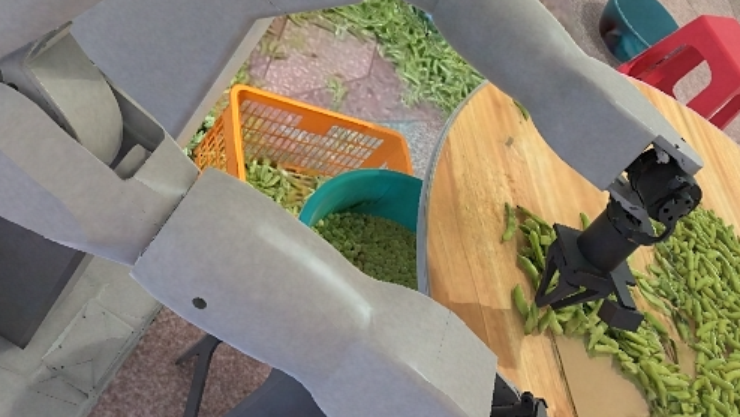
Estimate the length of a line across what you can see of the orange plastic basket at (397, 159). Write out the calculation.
Actual span ≈ 40.4 cm
Edge pixels: (205, 134), (387, 127)
Span in pixels = √((387 − 205)² + (134 − 127)²) = 182 px
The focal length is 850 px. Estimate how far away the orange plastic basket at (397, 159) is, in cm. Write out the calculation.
Distance = focal length × actual span / span in pixels = 850 × 40.4 / 182 = 188.7 cm
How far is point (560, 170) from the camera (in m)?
1.30
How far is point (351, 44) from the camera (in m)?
2.41
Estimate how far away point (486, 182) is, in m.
1.18
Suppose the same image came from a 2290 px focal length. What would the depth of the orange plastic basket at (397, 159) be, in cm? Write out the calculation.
Distance = focal length × actual span / span in pixels = 2290 × 40.4 / 182 = 508.3 cm
